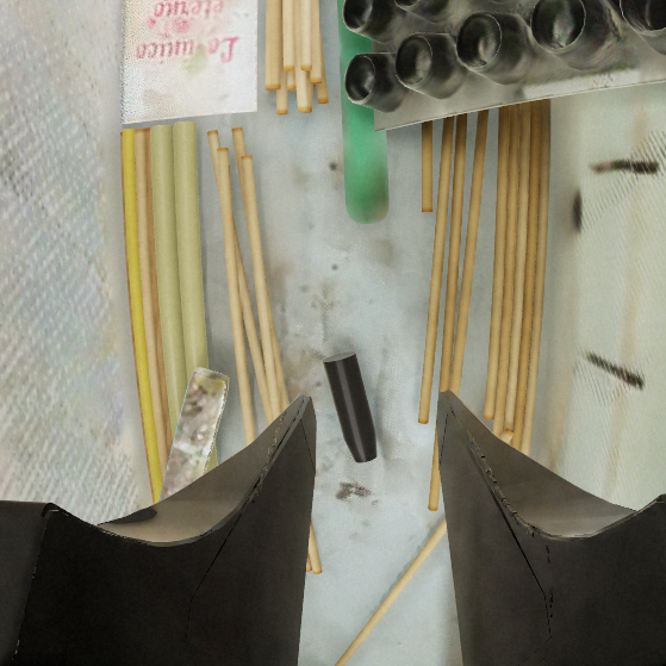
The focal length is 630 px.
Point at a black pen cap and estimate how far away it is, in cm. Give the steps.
Position in the image: (350, 392)
Edge pixels: (338, 353), (366, 462)
Apparent size = √((366 - 338)² + (462 - 353)²) = 113 px
Real size ≈ 3.4 cm
Depth = focal length · real size / apparent size = 630 · 3.4 / 113 = 19.0 cm
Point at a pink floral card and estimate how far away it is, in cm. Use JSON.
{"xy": [210, 48], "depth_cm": 16.9}
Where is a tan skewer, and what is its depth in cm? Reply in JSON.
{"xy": [257, 352], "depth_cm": 19.2}
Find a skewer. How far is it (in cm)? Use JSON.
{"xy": [460, 160], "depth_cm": 17.9}
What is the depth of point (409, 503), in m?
0.21
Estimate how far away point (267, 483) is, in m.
0.10
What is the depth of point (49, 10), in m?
0.12
